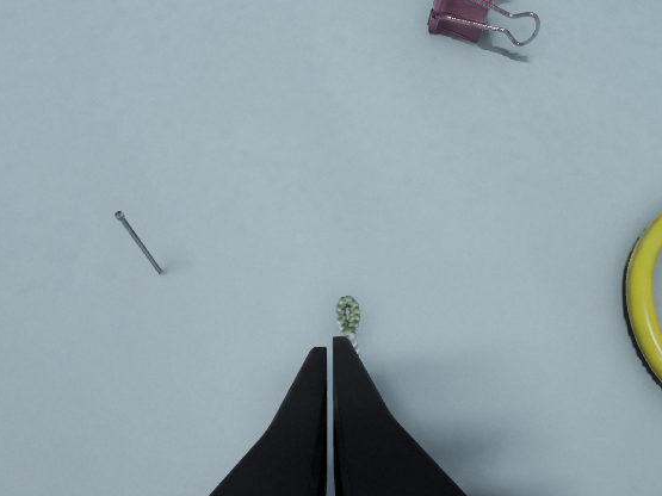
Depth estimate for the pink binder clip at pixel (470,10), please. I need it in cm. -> Roughly 19.2 centimetres
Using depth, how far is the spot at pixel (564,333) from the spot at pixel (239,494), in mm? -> Roughly 137 millimetres
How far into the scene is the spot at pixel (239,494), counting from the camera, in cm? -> Roughly 6.3 centimetres
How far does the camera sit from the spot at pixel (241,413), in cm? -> Roughly 16.1 centimetres
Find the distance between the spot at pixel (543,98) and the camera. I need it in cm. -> Roughly 19.7 centimetres
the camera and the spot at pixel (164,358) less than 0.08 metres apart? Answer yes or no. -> No
